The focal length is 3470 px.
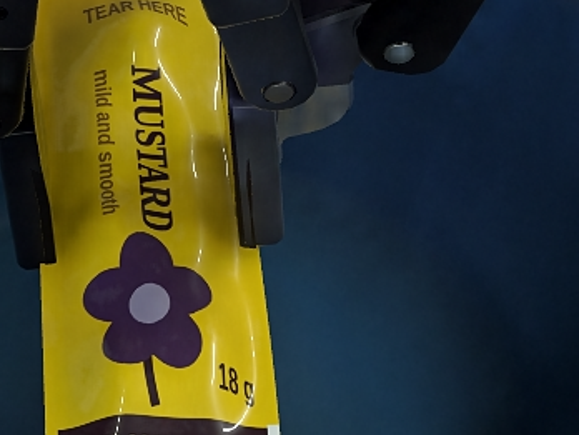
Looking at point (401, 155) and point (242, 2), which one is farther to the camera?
point (401, 155)

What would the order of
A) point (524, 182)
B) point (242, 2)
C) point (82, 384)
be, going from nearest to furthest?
point (242, 2)
point (82, 384)
point (524, 182)

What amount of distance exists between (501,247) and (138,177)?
0.070 meters

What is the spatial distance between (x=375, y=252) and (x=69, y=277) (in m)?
0.074

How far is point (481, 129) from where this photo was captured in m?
0.586

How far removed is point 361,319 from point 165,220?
0.058 meters

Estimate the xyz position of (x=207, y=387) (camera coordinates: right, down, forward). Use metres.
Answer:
(-0.013, 0.026, 0.534)

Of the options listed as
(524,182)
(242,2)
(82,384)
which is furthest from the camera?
(524,182)

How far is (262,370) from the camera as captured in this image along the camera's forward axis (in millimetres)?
540

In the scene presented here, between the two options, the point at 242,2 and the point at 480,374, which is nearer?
the point at 242,2

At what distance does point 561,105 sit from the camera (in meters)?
0.571

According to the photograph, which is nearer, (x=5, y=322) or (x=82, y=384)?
(x=82, y=384)

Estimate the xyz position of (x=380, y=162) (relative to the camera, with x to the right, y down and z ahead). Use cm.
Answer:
(1.6, -1.0, 60.2)

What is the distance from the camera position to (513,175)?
583mm

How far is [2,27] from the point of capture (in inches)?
19.39

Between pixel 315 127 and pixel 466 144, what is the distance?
0.204 ft

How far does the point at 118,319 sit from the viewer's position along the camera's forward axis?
0.540m

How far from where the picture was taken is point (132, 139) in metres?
0.558

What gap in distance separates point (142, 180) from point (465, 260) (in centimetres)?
7.0

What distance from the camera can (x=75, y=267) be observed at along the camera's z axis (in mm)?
548

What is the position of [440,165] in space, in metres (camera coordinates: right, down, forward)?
(0.026, -0.009, 0.595)

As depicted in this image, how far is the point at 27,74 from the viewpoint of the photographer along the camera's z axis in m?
0.530
